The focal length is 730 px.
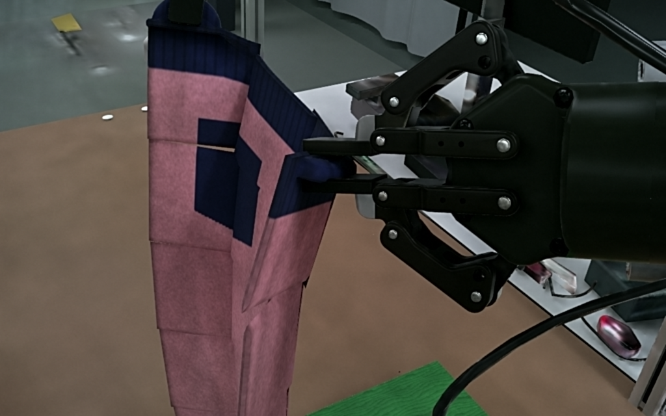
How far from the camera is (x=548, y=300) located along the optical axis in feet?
4.023

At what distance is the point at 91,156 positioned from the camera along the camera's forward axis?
4.862ft

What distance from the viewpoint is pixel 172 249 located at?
58.6 cm

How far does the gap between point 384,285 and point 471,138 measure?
3.019ft

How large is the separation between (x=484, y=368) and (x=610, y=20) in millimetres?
160

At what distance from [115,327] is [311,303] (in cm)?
30.2

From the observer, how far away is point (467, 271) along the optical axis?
329 mm

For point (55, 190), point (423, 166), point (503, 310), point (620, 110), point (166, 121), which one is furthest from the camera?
point (423, 166)

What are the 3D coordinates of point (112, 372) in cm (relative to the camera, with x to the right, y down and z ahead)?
(-30.7, 22.9, 102.1)

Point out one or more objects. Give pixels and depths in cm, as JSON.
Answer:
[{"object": "jogging trousers", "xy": [255, 273], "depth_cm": 35.9}]

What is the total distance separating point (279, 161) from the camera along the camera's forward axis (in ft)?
1.603

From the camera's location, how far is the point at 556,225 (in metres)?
0.312

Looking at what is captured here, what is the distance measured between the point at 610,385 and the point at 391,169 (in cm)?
64.3

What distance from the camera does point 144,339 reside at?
3.534 feet

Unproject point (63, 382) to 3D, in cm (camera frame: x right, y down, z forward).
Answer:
(-36.7, 23.8, 99.8)

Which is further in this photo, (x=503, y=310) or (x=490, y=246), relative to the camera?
(x=503, y=310)

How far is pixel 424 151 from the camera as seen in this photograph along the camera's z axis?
32.5 centimetres

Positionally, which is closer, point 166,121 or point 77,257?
point 166,121
